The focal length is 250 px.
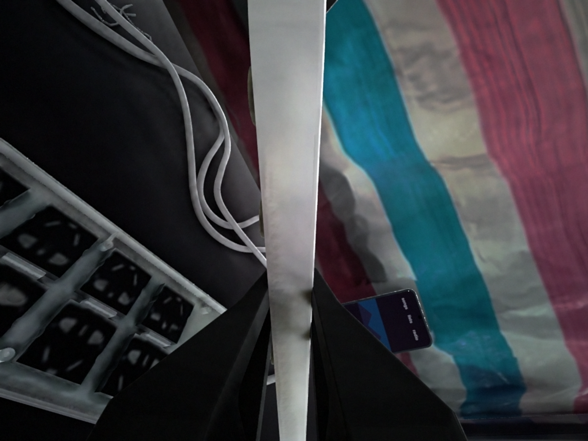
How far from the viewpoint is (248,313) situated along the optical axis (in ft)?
0.239

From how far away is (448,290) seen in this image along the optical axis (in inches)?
13.56

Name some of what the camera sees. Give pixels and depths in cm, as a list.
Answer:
- white power strip housing [277,107]: 6.0 cm
- white power cable [67,5]: 19.2 cm

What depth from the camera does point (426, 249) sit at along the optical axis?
1.102ft

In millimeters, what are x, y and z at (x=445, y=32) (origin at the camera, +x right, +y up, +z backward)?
(147, 181, -243)

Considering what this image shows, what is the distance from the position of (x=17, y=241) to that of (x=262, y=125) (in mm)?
155

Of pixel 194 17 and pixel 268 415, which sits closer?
pixel 268 415

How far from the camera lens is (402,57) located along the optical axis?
0.261 metres

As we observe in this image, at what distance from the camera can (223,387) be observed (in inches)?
1.86

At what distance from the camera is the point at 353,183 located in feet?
1.104

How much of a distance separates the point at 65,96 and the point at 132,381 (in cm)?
20.2

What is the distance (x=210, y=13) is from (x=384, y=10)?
0.722 ft

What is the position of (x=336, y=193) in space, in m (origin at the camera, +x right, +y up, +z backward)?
(0.059, 0.037, -0.347)

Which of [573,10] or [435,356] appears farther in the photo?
[435,356]

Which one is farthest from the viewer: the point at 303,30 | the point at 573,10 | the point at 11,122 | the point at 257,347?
the point at 573,10

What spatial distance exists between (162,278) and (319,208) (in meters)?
0.225

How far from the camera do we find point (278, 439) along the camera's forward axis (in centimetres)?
24.7

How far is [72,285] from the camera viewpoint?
0.149 meters
